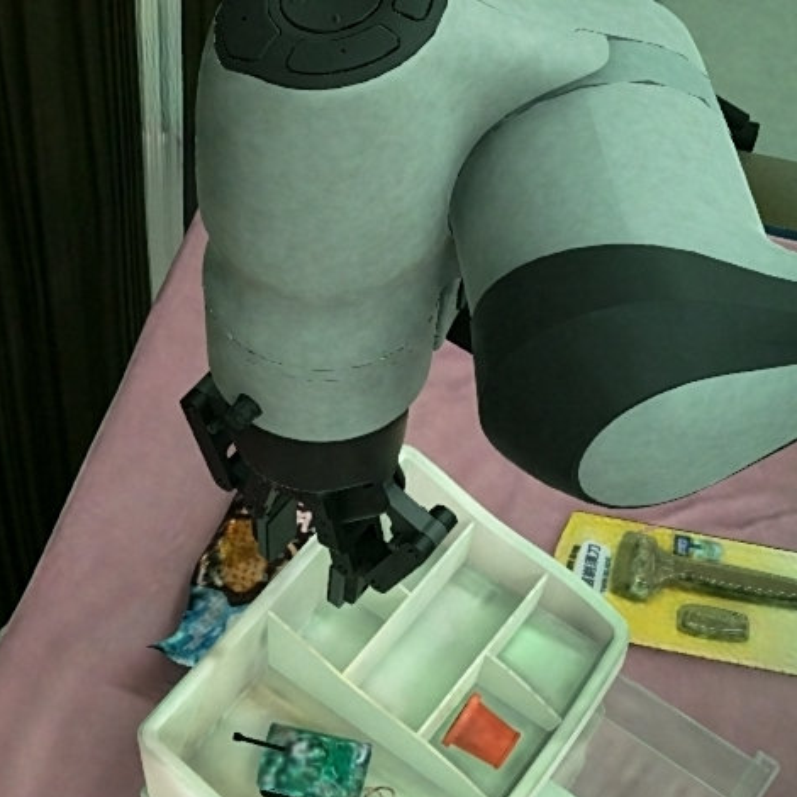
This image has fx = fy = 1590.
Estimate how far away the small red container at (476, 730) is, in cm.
74.5
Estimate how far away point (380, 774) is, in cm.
76.8
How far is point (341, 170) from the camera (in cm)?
48.0
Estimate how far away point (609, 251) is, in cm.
46.1
